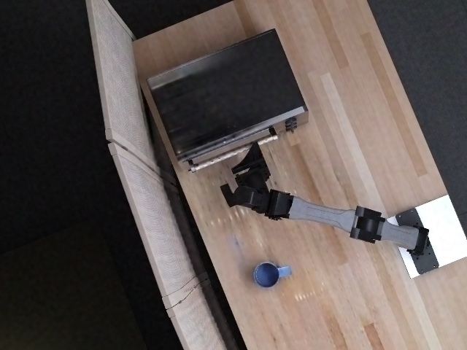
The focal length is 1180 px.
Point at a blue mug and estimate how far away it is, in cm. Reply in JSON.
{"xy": [264, 271], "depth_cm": 366.9}
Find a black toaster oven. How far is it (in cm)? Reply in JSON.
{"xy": [219, 112], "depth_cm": 348.0}
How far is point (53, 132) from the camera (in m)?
4.504
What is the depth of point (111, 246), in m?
4.472
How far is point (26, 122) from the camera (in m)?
4.509
